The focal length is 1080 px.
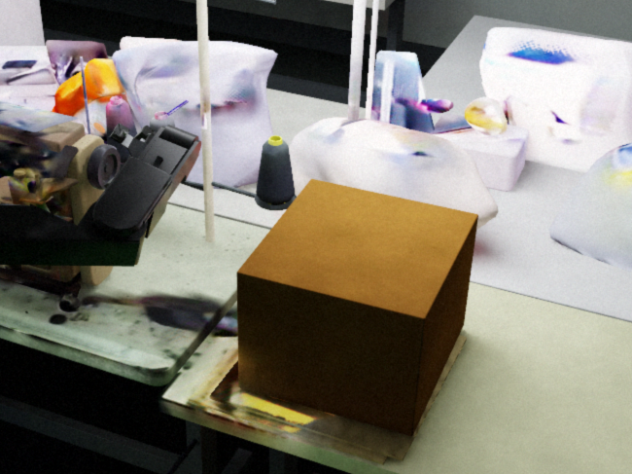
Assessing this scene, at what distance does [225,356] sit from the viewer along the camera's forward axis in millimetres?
2142

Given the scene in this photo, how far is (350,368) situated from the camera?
6.315ft

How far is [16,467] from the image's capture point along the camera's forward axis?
9.061ft

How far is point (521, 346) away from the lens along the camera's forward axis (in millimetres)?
2207

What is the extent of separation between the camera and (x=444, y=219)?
2.08 metres

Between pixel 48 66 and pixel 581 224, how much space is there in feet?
4.90

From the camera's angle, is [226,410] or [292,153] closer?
[226,410]

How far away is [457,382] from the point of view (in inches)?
82.92

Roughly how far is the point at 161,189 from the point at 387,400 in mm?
549

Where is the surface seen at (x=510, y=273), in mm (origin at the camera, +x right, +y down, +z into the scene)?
(434, 83, 2425)

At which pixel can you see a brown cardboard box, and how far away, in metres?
(357, 273), 1.915 metres

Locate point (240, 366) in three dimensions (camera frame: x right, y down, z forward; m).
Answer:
(-0.141, 0.243, 2.023)

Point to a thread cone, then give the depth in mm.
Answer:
(278, 155), 2249 mm

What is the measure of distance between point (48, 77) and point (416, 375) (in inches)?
62.76

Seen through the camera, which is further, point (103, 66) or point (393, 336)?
point (103, 66)

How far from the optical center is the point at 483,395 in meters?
2.07

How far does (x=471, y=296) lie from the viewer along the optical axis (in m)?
2.35

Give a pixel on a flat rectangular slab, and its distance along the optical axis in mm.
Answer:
[353, 432], 1959 mm

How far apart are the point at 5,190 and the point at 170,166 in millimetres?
686

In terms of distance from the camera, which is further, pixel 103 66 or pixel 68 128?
pixel 103 66
